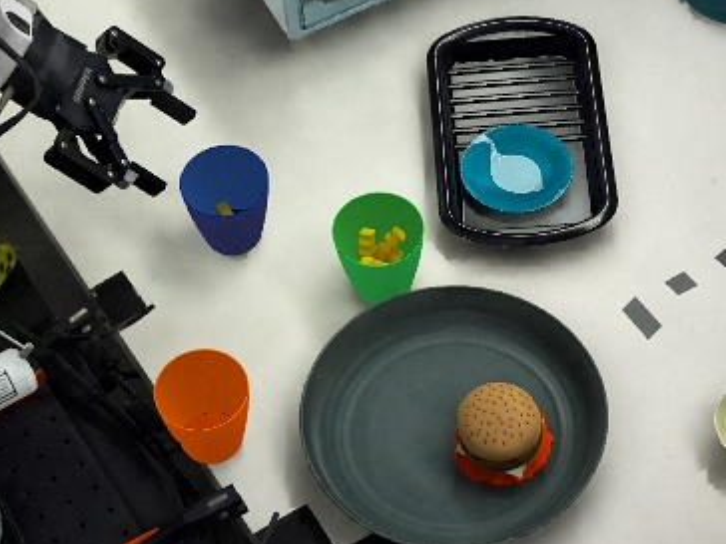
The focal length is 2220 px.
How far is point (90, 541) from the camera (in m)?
1.775
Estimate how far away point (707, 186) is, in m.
1.953
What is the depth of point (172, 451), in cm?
181.8
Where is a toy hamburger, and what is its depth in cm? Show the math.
Pixel: (497, 437)
Edges: (503, 383), (503, 486)
Apparent size = 486 - 383 = 103 px
True size ≈ 8.3 cm
Distance from the camera = focal length · true size / apparent size = 2220 · 8.3 / 103 = 178.9 cm
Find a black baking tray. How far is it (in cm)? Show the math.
Pixel: (473, 56)
Edges: (432, 141), (605, 122)
Apparent size = √((605 - 432)² + (141 - 122)²) = 174 px
True size ≈ 15.4 cm
Distance from the camera = focal length · true size / apparent size = 2220 · 15.4 / 174 = 196.5 cm
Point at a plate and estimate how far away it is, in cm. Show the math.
Pixel: (407, 379)
Edges: (299, 419), (608, 419)
Apparent size = 608 - 299 = 309 px
True size ≈ 25.0 cm
Distance from the camera = focal length · true size / apparent size = 2220 · 25.0 / 309 = 179.6 cm
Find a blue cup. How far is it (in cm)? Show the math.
Pixel: (244, 230)
Edges: (224, 145), (224, 255)
Apparent size = 255 - 145 = 110 px
True size ≈ 9.7 cm
Distance from the camera = focal length · true size / apparent size = 2220 · 9.7 / 110 = 195.8 cm
